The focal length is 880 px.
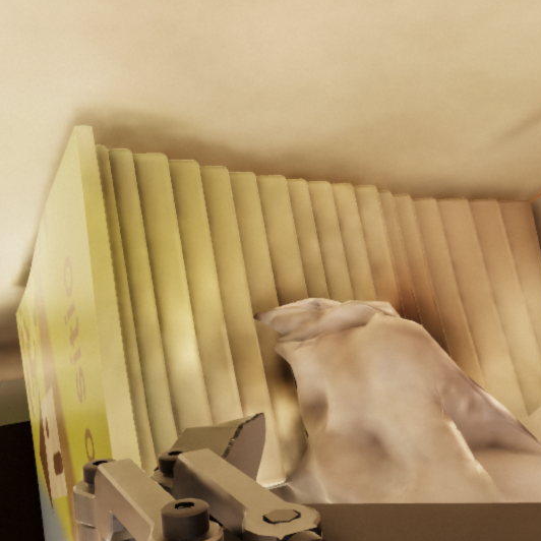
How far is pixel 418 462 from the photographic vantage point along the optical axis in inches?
9.51

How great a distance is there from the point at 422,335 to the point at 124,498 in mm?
137

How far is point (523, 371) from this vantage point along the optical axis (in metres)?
0.377

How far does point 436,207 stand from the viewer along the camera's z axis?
37.7cm

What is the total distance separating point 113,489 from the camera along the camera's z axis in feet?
0.467

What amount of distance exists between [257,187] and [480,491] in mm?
135

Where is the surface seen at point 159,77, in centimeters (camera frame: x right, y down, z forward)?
(-3.1, -5.5, 25.3)

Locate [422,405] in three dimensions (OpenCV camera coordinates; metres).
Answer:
(0.044, 0.039, 0.249)

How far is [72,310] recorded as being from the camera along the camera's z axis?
28.0 centimetres

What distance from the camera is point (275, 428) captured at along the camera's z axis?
0.283 m

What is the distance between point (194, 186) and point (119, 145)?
0.097ft

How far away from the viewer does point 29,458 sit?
436mm

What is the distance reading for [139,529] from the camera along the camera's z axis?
0.427 feet

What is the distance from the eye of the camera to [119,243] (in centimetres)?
26.3

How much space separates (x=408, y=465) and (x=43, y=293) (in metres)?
0.158

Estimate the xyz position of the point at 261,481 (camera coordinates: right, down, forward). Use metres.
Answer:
(-0.002, 0.066, 0.278)

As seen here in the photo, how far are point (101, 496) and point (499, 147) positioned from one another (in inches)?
9.67

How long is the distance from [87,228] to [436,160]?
6.14 inches
